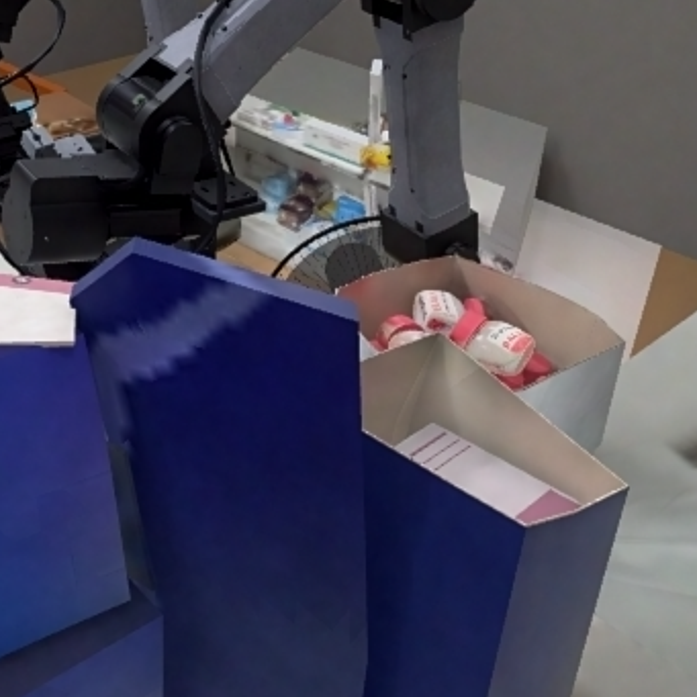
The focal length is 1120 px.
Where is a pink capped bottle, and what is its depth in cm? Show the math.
Location: (514, 354)
Edges: (474, 335), (526, 361)
Apparent size = √((526 - 474)² + (361 - 335)²) = 58 px
True size ≈ 4.0 cm
Distance from the camera = focal length × true size / apparent size = 1120 × 4.0 / 58 = 77.2 cm
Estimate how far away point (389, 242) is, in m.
1.05
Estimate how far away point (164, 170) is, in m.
0.78
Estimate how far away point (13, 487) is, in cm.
55.8
